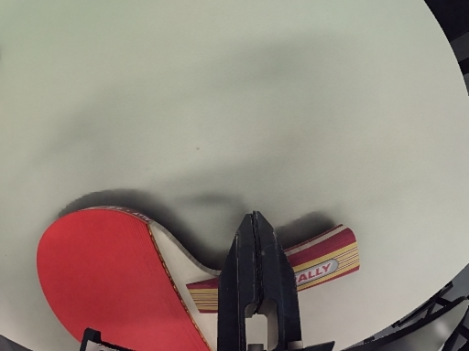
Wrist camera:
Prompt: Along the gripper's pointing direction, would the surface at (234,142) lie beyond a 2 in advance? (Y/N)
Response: N

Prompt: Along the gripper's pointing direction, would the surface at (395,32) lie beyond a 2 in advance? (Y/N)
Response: Y

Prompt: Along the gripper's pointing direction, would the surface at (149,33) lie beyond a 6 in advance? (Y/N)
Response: N

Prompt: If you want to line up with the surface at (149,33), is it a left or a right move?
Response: left

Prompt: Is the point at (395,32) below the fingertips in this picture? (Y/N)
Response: N

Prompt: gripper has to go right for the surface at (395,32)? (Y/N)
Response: Y

